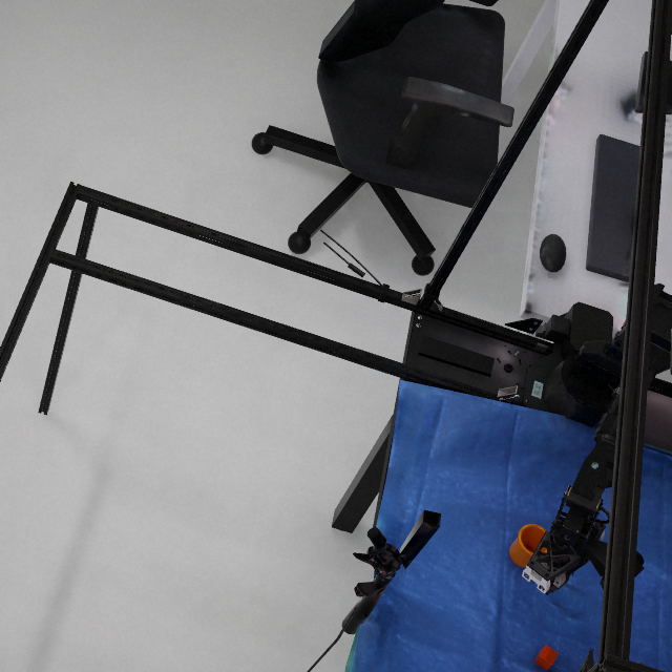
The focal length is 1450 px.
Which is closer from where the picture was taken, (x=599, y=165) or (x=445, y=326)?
(x=445, y=326)

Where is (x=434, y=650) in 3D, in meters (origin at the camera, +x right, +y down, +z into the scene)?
(0.156, 0.501, 2.311)

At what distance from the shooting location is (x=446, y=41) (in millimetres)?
3626

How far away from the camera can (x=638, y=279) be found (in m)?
1.457

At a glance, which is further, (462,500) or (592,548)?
(462,500)

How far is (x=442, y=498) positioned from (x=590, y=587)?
0.959 feet

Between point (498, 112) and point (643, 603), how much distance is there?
1.184 m

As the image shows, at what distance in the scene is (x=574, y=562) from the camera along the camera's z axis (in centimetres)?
221.1

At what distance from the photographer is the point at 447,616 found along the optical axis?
235.3cm

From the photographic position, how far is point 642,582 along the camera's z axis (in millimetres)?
2500

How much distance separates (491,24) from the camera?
3.714m

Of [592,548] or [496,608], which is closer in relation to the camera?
[592,548]

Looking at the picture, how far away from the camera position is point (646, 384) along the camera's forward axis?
54.33 inches

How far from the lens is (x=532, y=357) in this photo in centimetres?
271.9

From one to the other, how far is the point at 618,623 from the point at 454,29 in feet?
8.649

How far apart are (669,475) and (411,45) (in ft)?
4.682

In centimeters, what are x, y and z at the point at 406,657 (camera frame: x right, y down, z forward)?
(11.2, 50.8, 229.0)
